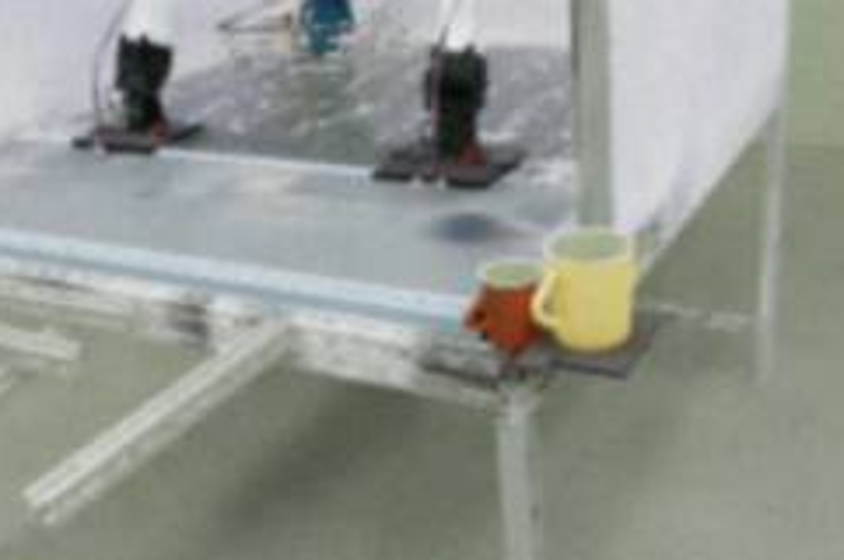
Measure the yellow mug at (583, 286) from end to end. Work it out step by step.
Actual size ≈ 12.3 cm
Edges: (583, 227), (583, 350)
Size in pixels = 350 - 227 = 123 px
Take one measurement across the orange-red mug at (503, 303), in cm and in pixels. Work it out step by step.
Actual size ≈ 8.9 cm
Edges: (501, 346), (506, 259)
Size in pixels = sqrt((506 - 501)^2 + (346 - 259)^2) = 87 px
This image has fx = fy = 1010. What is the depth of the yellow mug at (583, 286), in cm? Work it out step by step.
Depth = focal length * actual size / size in pixels = 1010 * 12.3 / 123 = 101.0 cm
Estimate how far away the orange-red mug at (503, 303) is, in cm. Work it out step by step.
Depth = focal length * actual size / size in pixels = 1010 * 8.9 / 87 = 103.3 cm
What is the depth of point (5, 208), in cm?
146.2
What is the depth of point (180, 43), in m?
2.239
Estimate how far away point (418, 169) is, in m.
1.452
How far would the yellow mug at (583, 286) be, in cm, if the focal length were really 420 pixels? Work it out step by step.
Depth = focal length * actual size / size in pixels = 420 * 12.3 / 123 = 42.0 cm
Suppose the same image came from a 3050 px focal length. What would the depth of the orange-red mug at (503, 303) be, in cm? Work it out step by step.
Depth = focal length * actual size / size in pixels = 3050 * 8.9 / 87 = 312.0 cm
